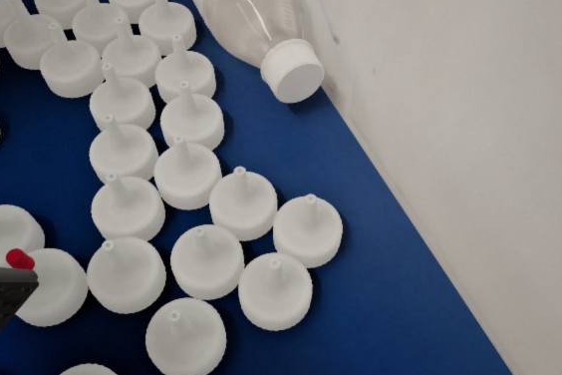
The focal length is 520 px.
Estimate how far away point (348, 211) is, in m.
0.266
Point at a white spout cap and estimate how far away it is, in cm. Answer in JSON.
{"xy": [121, 287], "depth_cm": 22.7}
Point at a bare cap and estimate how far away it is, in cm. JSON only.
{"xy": [273, 286], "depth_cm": 22.1}
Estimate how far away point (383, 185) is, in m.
0.274
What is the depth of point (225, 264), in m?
0.234
